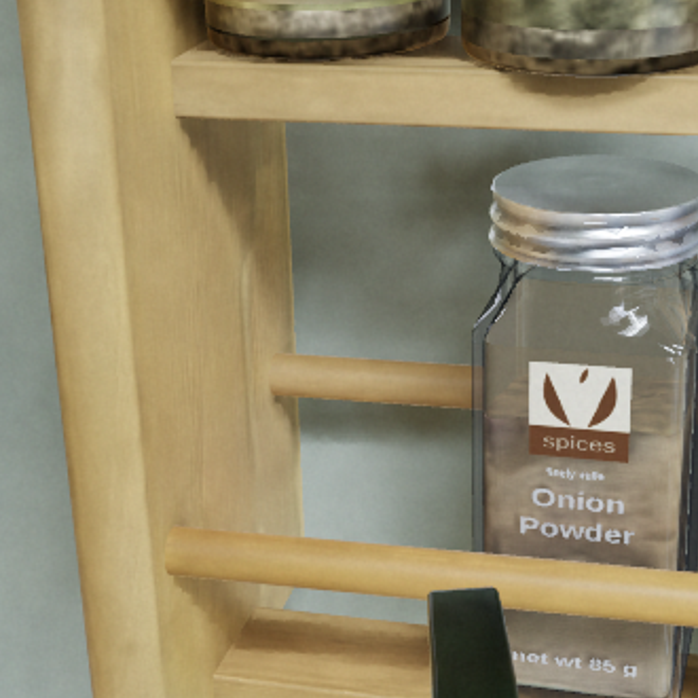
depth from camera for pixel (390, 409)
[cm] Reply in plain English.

The distance between the lens and pixel (390, 409) is 38.5 cm.

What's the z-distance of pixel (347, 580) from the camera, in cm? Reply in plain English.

Pixel (347, 580) is at a depth of 30.3 cm.

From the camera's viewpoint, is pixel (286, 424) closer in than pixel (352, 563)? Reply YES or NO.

NO

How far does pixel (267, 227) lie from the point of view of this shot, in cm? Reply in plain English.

Pixel (267, 227) has a depth from the camera of 35.8 cm.

